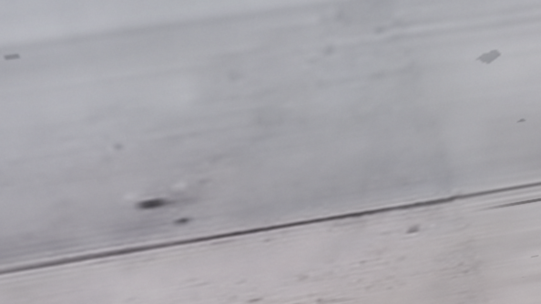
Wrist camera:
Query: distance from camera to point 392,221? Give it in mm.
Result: Approximately 174 mm
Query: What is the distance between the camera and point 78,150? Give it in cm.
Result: Approximately 12.8 cm
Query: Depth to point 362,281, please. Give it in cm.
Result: Approximately 20.0 cm
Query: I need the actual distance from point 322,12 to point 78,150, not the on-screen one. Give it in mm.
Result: Approximately 61 mm
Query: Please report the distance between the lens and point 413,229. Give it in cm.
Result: Approximately 18.0 cm
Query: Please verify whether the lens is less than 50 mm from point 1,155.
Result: No
